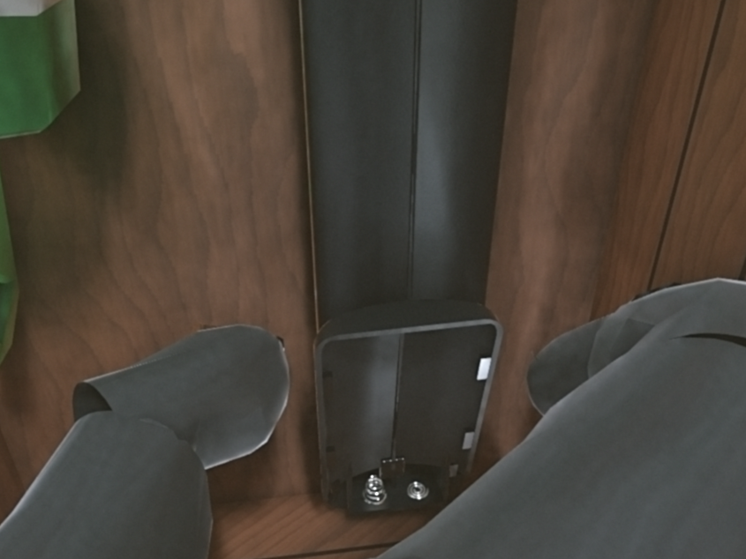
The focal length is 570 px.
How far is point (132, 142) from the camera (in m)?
0.106
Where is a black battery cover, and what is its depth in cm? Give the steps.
Location: (390, 365)
Edge pixels: (317, 402), (488, 392)
Span in pixels = sqrt((488 - 317)^2 + (402 - 392)^2) = 171 px
Physical span ≈ 3.6 cm
Depth = focal length * physical span / span in pixels = 570 * 3.6 / 171 = 12.0 cm
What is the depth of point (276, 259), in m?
0.122
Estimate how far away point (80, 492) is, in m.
0.065
